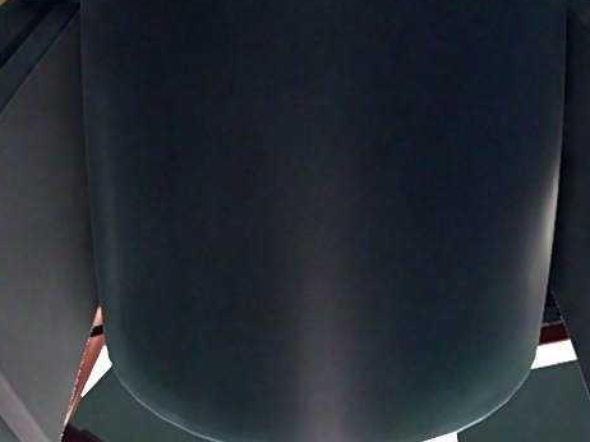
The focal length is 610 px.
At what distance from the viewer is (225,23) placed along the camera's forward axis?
1.46 inches

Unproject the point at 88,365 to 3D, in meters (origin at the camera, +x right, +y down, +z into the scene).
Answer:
(-0.160, 0.118, 0.457)

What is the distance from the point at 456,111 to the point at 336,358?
1.9cm

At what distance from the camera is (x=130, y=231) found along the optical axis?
4.6 centimetres

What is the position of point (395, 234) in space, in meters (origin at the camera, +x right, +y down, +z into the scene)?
(0.007, 0.001, 0.040)

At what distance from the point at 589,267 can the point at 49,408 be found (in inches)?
1.89

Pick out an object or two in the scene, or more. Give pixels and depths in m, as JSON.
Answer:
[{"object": "dark cylinder", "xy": [344, 290], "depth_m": 0.041}]

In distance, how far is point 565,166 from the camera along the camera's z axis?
0.054 metres

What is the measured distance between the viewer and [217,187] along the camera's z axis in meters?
0.040

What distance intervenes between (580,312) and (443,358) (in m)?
0.017

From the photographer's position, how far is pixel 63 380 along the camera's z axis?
0.052 metres

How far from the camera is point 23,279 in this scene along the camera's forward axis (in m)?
0.046

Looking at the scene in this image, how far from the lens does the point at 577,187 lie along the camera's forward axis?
5.1 cm

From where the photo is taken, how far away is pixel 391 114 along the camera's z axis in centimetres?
3.8
